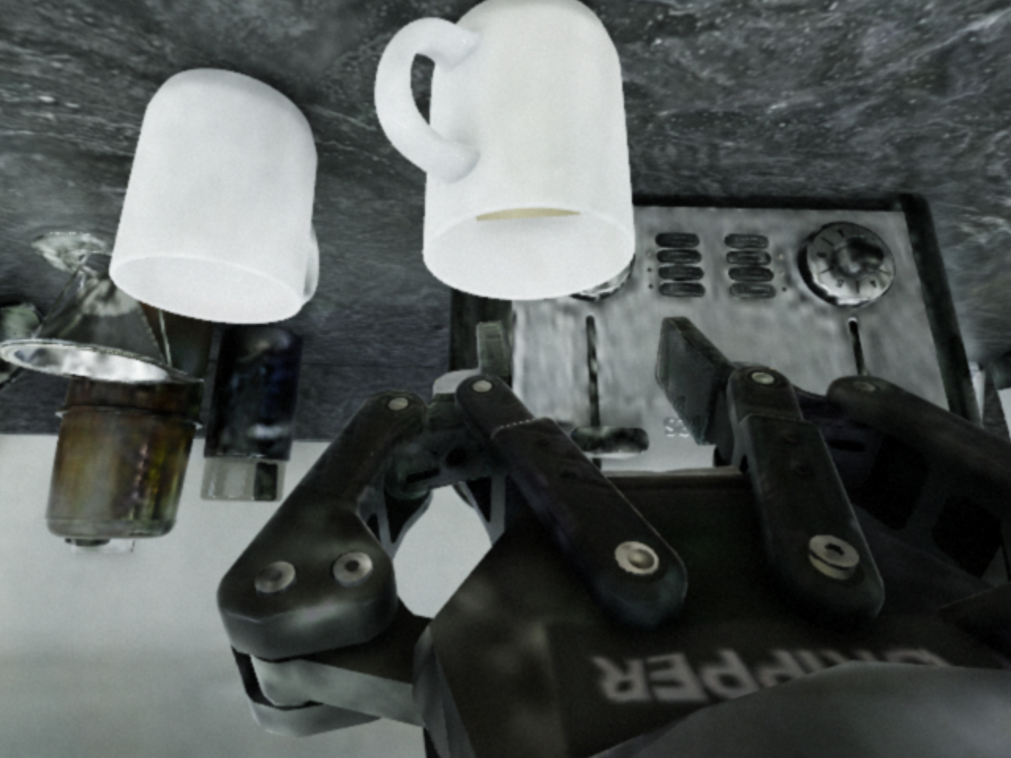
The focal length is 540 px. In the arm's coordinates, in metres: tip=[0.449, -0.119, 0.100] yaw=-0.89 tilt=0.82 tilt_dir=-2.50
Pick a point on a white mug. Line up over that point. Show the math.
White mug: at (250, 237)
Where the gripper would land: (565, 46)
Gap right in the image: about -0.122 m
Gap up in the image: about -0.030 m
Image right, in the arm's axes = (cos(yaw), sin(yaw)) = (cos(-0.89), sin(-0.89)) = (0.629, -0.777)
Image up, in the arm's axes = (-sin(yaw), cos(yaw)) = (0.777, 0.629)
Move = gap right * image right + gap up * image up = -0.122 * (0.629, -0.777) + (-0.030) * (0.777, 0.629) = (-0.100, 0.076) m
New position = tip + move = (0.449, -0.119) + (-0.100, 0.076) = (0.349, -0.043) m
Length of the move = sqrt((-0.100)^2 + 0.076^2) = 0.126 m
Lined up before the move (within 0.02 m)? 0.126 >= 0.02, so no
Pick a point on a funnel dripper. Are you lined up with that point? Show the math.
Funnel dripper: at (97, 315)
Where the gripper would land: (565, 46)
Gap right in the image: about -0.299 m
Gap up in the image: about -0.189 m
Image right, in the arm's axes = (cos(yaw), sin(yaw)) = (cos(-0.89), sin(-0.89)) = (0.629, -0.777)
Image up, in the arm's axes = (-sin(yaw), cos(yaw)) = (0.777, 0.629)
Move = gap right * image right + gap up * image up = -0.299 * (0.629, -0.777) + (-0.189) * (0.777, 0.629) = (-0.335, 0.113) m
New position = tip + move = (0.449, -0.119) + (-0.335, 0.113) = (0.114, -0.006) m
Length of the move = sqrt((-0.335)^2 + 0.113^2) = 0.354 m
Lined up (within 0.02 m)? 0.354 >= 0.02, so no
